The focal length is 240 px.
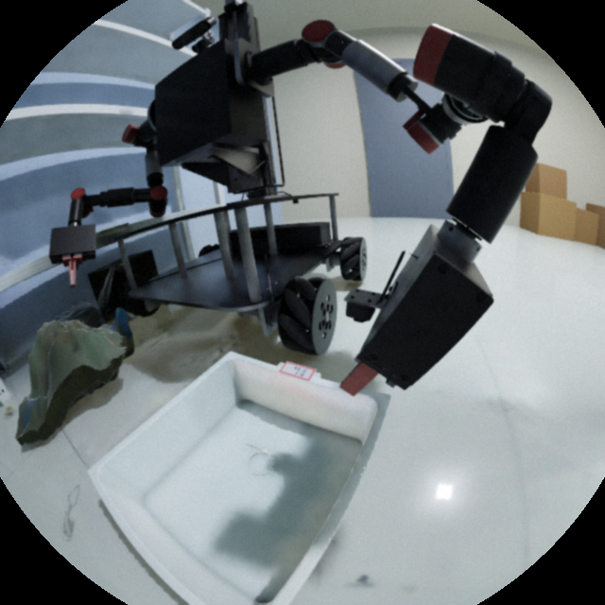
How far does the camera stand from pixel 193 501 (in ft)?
0.680

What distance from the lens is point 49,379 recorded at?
283mm

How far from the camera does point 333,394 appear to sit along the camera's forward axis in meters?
0.284

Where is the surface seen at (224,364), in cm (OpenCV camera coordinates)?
(-12.1, 9.6, 35.2)

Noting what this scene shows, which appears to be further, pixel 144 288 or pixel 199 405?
pixel 144 288

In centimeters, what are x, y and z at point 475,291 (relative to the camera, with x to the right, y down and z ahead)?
(9.0, -0.6, 10.3)

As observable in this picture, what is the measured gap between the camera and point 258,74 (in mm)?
388

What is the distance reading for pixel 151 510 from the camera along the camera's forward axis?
18.2cm

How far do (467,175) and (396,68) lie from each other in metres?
0.337

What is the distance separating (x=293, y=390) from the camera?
31.7 centimetres

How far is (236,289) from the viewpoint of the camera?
49.2 centimetres

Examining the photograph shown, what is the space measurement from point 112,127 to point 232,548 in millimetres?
1505

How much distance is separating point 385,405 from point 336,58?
0.666m

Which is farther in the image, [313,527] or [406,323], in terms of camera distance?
[313,527]

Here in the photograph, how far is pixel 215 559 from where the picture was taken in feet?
0.456

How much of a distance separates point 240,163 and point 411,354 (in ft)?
2.186

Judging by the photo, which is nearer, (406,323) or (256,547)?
(406,323)
